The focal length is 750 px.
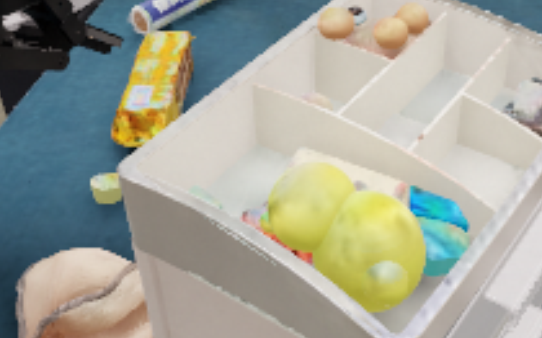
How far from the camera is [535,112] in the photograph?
1.245ft

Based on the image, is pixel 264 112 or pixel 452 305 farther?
pixel 264 112

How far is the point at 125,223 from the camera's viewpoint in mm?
646

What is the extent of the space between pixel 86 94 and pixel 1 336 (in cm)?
30.9

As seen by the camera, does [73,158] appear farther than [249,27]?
No

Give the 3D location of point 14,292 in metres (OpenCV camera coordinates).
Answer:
(-0.203, 0.097, 0.596)

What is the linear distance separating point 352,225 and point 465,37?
18.1 cm

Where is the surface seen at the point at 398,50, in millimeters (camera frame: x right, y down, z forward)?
(67, -63, 394)

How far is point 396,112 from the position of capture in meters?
0.406

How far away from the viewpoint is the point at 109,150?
2.367 ft

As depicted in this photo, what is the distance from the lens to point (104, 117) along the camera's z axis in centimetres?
76.3

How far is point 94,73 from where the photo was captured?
2.712 ft

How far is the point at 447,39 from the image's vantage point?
16.73 inches

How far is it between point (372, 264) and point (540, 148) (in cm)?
12.5

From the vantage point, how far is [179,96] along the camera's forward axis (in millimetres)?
743

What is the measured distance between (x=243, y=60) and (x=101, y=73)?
0.524 feet

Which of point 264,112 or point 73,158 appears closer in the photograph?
point 264,112
